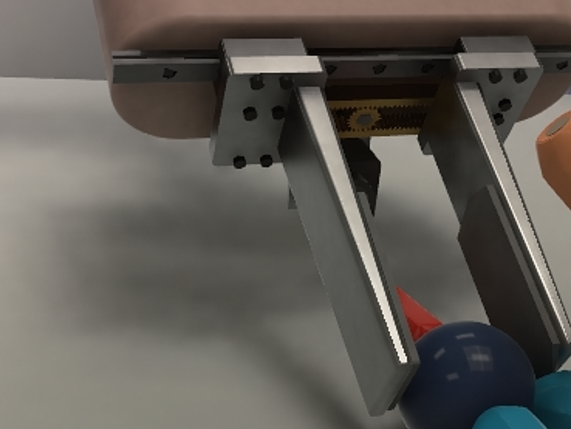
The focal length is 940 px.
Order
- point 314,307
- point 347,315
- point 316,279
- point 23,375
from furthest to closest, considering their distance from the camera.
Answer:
point 316,279
point 314,307
point 23,375
point 347,315

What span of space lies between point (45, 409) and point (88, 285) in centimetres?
7.6

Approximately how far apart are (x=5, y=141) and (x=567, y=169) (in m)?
0.34

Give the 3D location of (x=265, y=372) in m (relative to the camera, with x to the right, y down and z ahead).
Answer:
(-0.006, 0.045, 0.267)

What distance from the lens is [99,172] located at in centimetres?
42.6

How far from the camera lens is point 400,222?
38.5 cm

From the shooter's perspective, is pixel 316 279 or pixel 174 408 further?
pixel 316 279

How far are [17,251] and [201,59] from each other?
4.94 inches

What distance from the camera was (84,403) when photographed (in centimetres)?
24.9

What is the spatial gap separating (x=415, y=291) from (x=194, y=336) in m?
0.08

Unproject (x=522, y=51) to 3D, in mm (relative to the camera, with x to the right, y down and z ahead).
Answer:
(69, -47, 272)

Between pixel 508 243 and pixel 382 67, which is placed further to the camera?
pixel 382 67

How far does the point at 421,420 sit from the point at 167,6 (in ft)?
0.41

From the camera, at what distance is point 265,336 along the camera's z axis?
287 mm

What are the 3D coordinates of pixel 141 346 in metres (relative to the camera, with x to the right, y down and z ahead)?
(-0.042, 0.039, 0.279)

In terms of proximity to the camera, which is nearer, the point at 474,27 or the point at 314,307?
the point at 474,27

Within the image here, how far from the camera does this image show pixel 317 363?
27.3 cm

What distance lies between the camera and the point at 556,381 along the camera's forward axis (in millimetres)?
219

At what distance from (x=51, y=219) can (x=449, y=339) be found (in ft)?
0.66

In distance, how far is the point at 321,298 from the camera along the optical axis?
0.31 m

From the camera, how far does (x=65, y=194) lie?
15.66 inches

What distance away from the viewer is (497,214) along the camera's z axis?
0.24 meters

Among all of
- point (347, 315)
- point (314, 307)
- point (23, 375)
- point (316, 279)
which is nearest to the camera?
point (347, 315)
